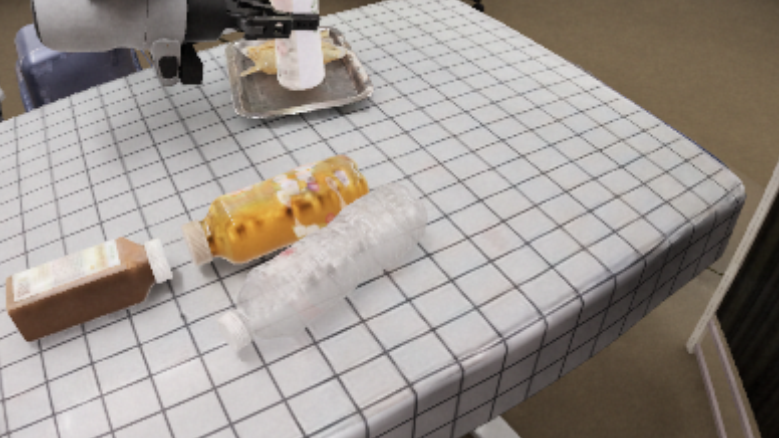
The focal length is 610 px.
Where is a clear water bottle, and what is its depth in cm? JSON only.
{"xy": [320, 286], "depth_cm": 49.7}
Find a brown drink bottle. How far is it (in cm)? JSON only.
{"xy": [67, 296], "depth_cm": 49.3}
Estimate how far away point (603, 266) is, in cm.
57.7
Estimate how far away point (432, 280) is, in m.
0.568
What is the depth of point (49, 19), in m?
0.559
